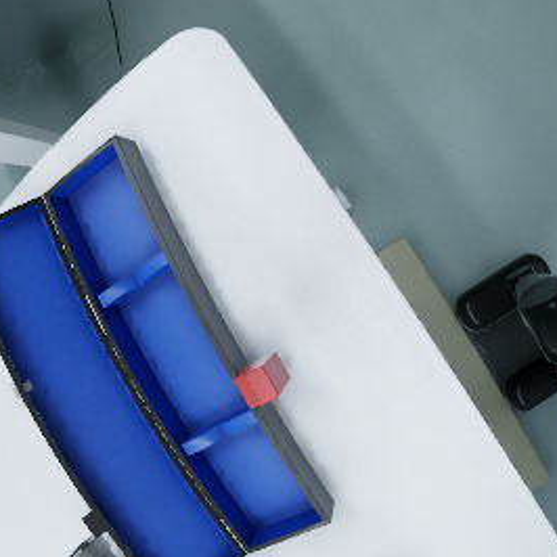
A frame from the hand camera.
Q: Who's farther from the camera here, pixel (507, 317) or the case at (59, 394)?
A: pixel (507, 317)
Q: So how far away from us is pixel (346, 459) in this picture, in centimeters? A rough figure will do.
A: approximately 26 centimeters
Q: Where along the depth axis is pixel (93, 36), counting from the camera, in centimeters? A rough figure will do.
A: approximately 113 centimeters
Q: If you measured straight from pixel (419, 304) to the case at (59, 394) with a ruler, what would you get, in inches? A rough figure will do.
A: approximately 33 inches
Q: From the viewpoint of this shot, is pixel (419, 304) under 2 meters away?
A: yes
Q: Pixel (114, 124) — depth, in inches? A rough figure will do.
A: approximately 11 inches
